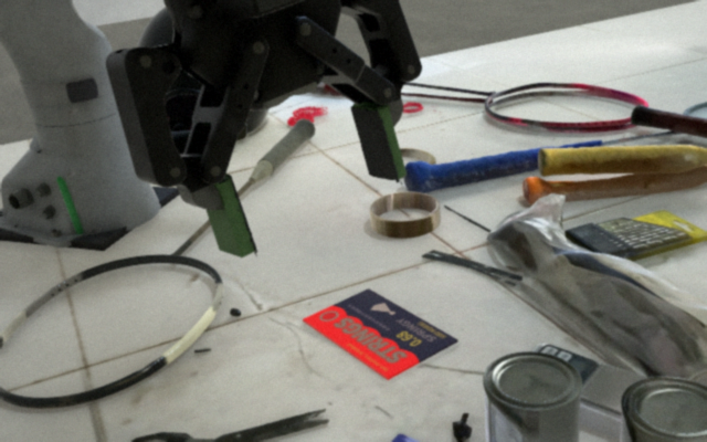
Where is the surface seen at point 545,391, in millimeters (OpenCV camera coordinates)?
(129, 115, 532)

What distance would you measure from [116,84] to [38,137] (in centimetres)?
68.8

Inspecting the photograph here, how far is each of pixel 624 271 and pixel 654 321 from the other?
79 millimetres

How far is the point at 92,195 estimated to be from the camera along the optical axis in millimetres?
960

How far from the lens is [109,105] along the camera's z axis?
94.8 cm

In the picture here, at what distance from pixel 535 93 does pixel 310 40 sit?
1.036 metres

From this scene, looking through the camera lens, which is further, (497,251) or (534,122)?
(534,122)

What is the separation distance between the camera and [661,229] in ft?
2.759

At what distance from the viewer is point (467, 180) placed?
3.354 ft

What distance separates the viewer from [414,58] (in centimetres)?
40.2

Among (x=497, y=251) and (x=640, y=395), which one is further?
(x=497, y=251)

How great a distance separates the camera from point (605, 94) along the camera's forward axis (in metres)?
1.288

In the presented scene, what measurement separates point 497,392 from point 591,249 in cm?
32.9

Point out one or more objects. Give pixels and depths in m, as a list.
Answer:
- yellow grip racket [652,160]: 0.933 m
- orange grip racket [637,185]: 0.945 m
- crumpled plastic bag [554,267]: 0.753 m
- dark red racket handle [667,122]: 1.088 m
- metal can [541,421]: 0.516 m

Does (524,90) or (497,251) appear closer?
(497,251)

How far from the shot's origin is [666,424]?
1.615ft

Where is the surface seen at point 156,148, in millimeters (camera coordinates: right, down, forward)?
(-83, -30, 332)

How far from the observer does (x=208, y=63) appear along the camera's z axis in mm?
344
